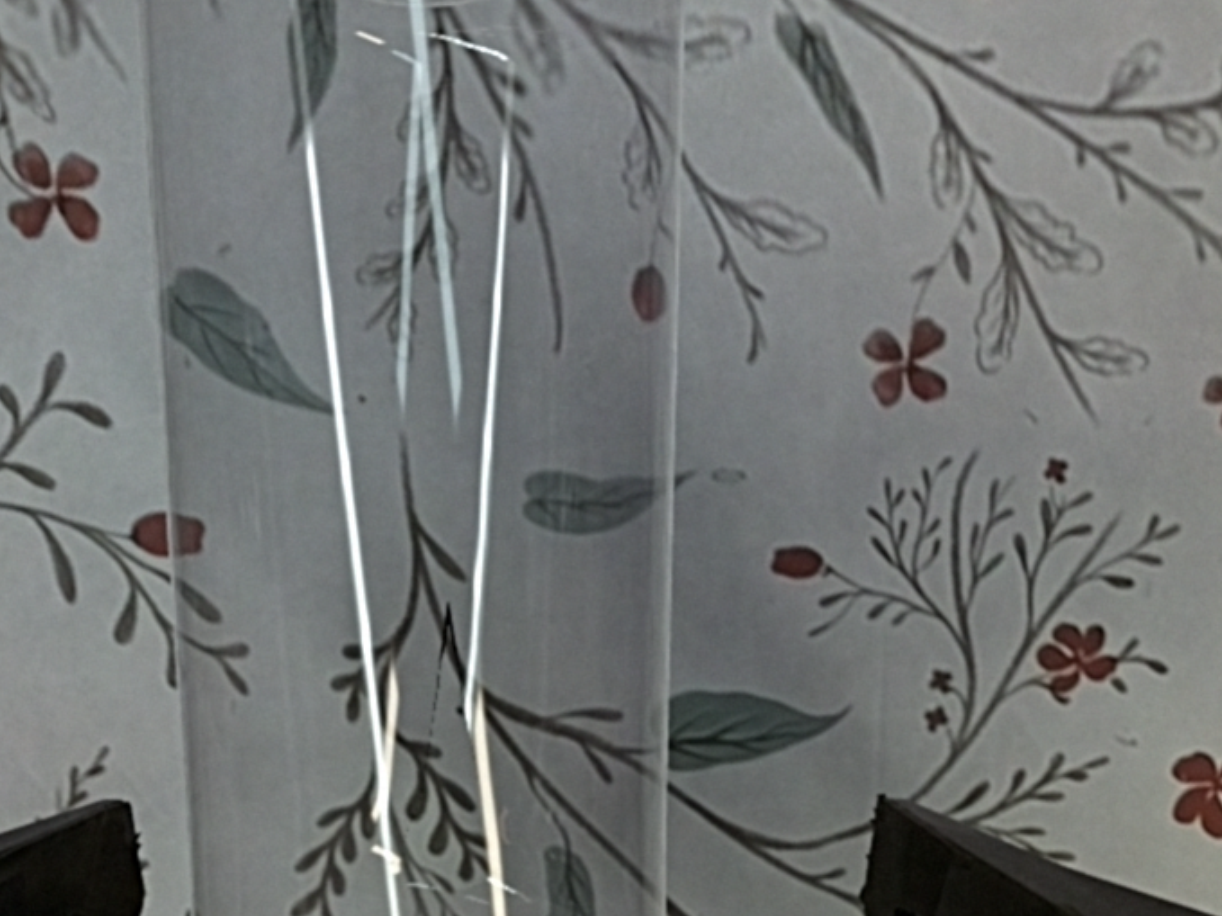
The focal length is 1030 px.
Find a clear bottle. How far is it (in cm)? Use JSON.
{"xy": [503, 195], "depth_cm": 9.7}
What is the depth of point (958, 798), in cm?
17.5
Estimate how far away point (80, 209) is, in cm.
15.5
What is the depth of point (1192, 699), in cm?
17.4
